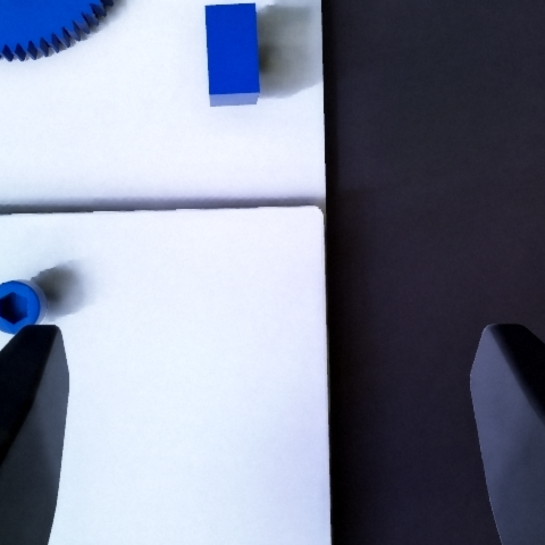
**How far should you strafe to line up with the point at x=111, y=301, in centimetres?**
From here, 3.4 centimetres to the left.

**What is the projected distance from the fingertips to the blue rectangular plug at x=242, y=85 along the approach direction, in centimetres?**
It's 10.1 centimetres.

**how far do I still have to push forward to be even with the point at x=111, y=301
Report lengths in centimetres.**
Something like 7.9 centimetres.

